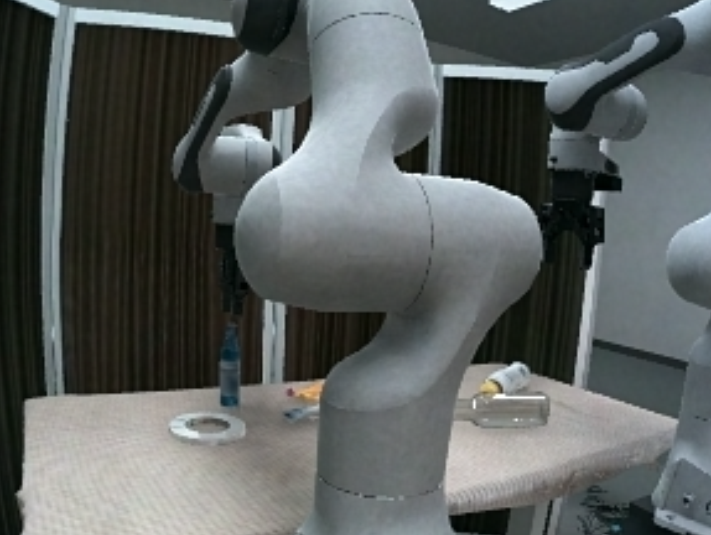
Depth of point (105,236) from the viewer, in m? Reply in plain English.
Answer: From where the picture was taken, point (105,236) is about 1.330 meters away.
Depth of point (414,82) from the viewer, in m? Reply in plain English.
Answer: From where the picture was taken, point (414,82) is about 0.474 meters away.
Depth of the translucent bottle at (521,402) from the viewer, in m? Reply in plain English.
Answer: From where the picture was taken, the translucent bottle at (521,402) is about 1.057 meters away.
